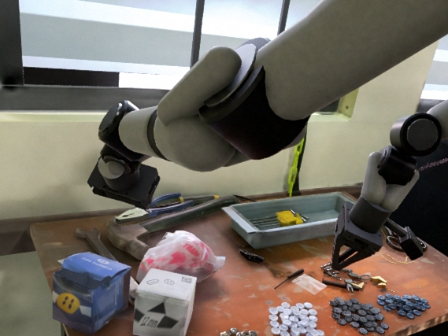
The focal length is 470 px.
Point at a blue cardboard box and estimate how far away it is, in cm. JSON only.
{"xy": [79, 297], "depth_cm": 61.4}
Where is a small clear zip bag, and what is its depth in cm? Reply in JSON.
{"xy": [312, 284], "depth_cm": 82.3}
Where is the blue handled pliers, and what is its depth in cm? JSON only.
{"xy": [138, 216], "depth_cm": 87.2}
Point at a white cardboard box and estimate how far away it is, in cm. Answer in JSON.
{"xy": [151, 315], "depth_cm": 62.7}
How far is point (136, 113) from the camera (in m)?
0.547
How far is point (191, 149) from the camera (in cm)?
42.5
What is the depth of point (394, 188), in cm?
73.3
